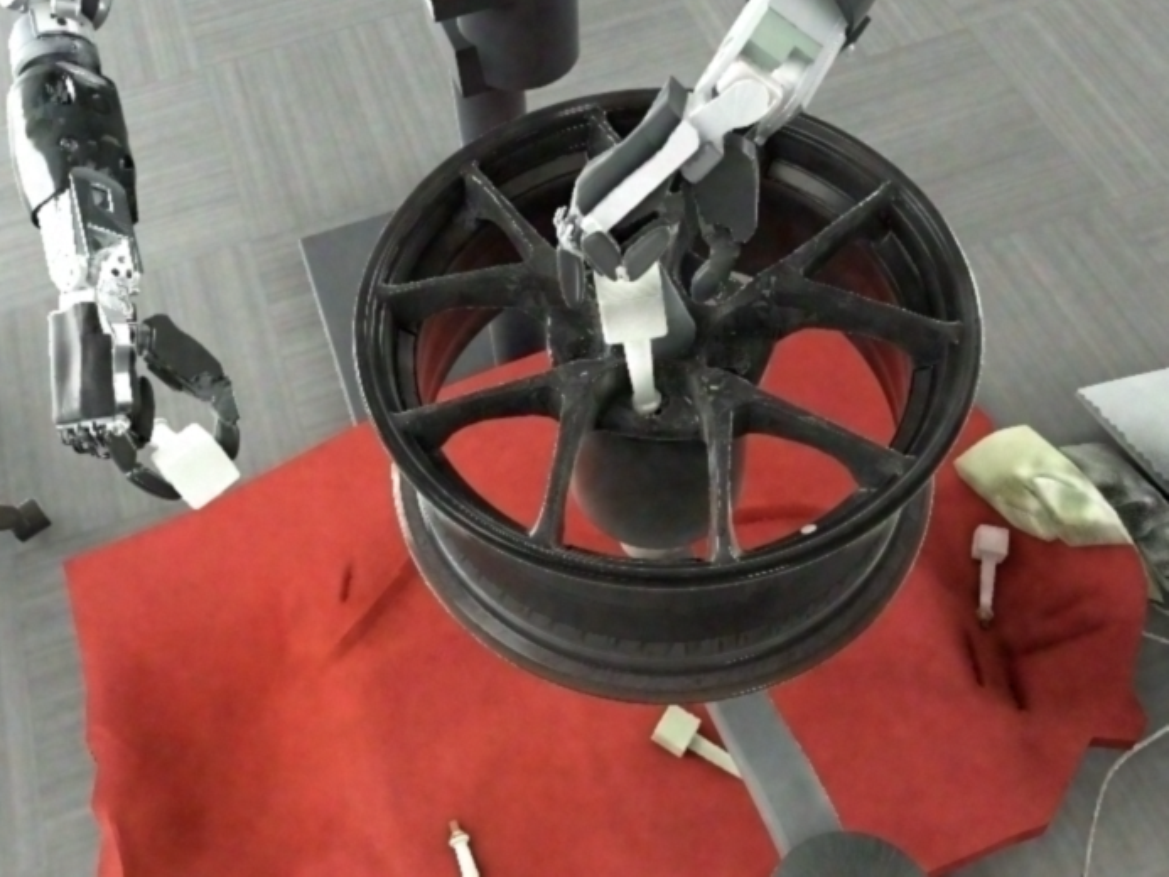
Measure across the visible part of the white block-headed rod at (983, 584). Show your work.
Actual size ≈ 14.0 cm
Opposite edges: (979, 618), (992, 526)
Size in pixels = √((992 - 979)² + (618 - 526)²) = 93 px
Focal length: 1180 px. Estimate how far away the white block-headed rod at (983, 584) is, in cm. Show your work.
Distance = focal length × actual size / size in pixels = 1180 × 14.0 / 93 = 177.6 cm
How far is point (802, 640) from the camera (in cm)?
90.0
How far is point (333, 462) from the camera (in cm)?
172.8
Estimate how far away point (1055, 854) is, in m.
1.578
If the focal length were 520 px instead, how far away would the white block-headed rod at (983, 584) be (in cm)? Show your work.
Distance = focal length × actual size / size in pixels = 520 × 14.0 / 93 = 78.3 cm
